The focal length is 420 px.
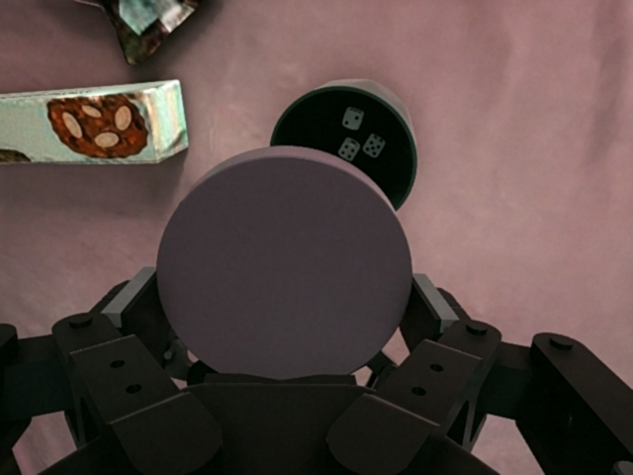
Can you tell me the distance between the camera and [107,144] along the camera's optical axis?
0.281 metres

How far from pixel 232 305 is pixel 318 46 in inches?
7.38

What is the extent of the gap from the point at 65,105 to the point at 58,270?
7.86 inches

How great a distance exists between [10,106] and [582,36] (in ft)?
1.155

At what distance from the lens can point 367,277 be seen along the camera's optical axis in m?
0.135

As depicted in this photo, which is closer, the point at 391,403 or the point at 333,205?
the point at 391,403

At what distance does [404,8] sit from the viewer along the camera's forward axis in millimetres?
239

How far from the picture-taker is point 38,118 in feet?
0.931

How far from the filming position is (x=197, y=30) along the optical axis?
0.271 meters

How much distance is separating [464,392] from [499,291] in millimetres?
255

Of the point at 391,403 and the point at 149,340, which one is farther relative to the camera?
the point at 149,340

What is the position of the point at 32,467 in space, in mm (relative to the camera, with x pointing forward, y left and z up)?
(631, 423, -342)

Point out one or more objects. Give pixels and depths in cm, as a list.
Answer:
- dish (339, 290): 13.6 cm
- white die (348, 152): 27.2 cm

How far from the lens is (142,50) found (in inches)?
10.76

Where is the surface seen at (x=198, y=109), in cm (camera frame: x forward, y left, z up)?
(29.8, 8.3, 9.0)

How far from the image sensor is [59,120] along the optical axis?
0.280 meters

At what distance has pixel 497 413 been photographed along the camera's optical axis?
4.10 inches

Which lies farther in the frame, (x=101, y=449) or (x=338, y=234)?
(x=338, y=234)
